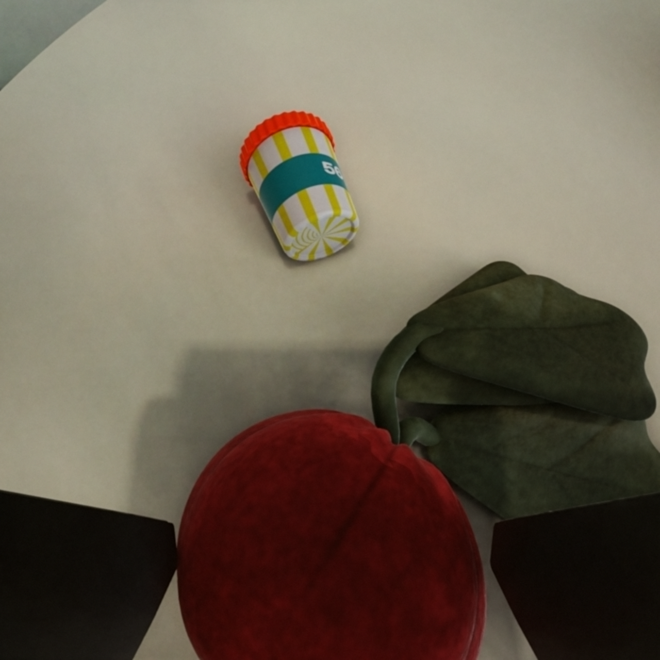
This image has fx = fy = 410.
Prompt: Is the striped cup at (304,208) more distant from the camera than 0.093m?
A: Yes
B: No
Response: A

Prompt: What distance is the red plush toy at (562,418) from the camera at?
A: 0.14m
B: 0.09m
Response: A

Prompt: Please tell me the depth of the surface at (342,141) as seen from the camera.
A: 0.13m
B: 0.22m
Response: B

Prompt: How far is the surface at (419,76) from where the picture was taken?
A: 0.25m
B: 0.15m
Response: A

